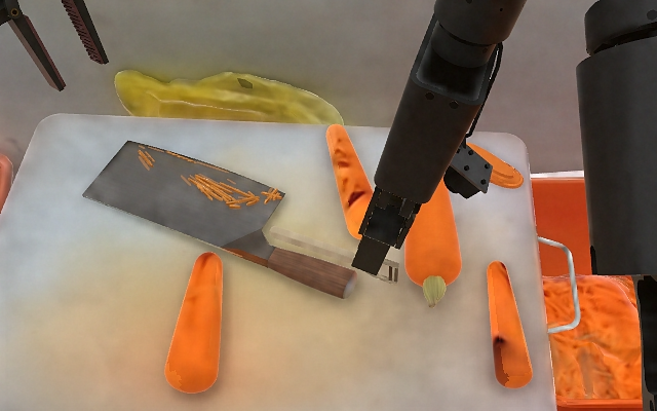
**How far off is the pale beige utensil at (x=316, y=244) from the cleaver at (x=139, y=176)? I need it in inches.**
9.9

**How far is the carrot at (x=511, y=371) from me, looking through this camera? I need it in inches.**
23.6

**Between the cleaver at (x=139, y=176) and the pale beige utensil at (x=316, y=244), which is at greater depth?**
cleaver

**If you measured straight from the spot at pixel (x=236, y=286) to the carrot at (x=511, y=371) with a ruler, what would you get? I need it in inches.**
10.5

